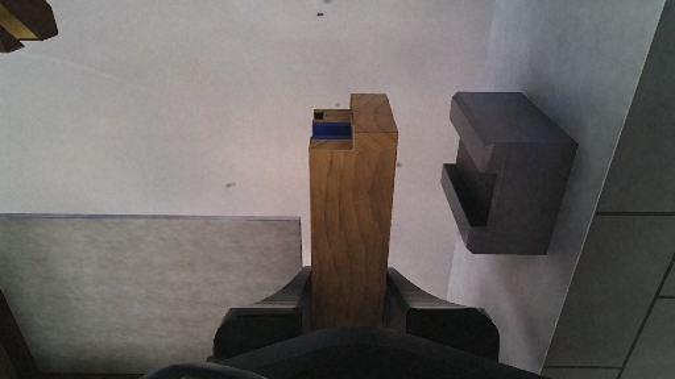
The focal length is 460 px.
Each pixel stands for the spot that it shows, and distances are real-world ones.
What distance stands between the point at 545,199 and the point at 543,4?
64 mm

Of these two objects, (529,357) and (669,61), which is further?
(529,357)

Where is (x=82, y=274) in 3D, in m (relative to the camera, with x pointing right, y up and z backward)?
(-0.114, -0.038, -0.204)

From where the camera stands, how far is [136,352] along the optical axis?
229mm

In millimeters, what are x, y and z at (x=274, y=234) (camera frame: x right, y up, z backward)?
(-26, -19, -193)

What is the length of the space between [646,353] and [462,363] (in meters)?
0.08

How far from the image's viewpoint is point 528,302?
0.16 meters

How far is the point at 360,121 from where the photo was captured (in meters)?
0.14

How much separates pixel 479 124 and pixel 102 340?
0.672ft

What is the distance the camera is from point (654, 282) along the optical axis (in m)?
0.13

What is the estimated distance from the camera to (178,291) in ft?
0.69

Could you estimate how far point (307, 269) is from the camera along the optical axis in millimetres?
183

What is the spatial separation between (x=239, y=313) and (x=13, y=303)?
0.16 m

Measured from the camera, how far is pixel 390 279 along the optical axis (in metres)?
0.17

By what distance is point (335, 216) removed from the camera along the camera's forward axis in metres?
0.14

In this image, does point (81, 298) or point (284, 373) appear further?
point (81, 298)

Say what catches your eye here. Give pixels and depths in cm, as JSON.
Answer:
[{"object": "wooden beam", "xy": [348, 182], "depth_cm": 13.9}]

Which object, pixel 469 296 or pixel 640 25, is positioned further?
pixel 469 296
